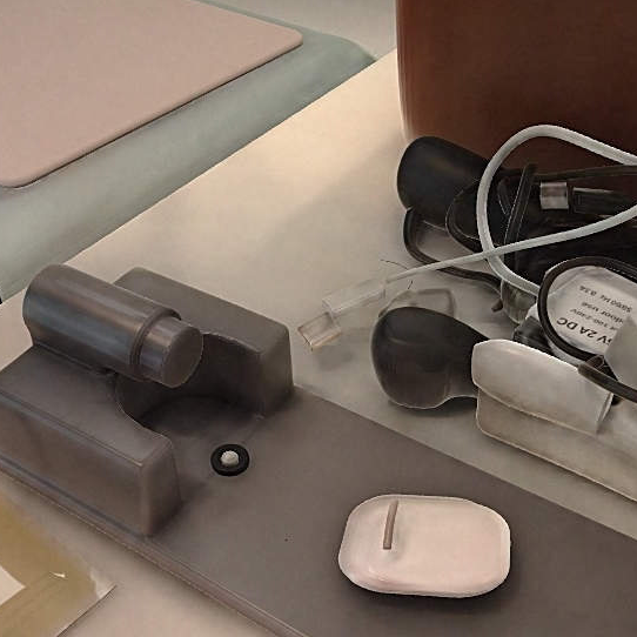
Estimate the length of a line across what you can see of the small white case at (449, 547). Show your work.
Actual size ≈ 5.7 cm
Edges: (343, 540), (510, 551)
Apparent size = √((510 − 343)² + (551 − 540)²) = 167 px
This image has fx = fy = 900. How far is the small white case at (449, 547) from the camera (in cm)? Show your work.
Depth = focal length × actual size ÷ apparent size = 900 × 5.7 ÷ 167 = 30.7 cm
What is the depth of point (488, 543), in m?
0.302
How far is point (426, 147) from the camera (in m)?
0.460
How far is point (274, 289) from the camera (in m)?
0.446
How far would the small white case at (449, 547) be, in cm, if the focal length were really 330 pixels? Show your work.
Depth = focal length × actual size ÷ apparent size = 330 × 5.7 ÷ 167 = 11.3 cm
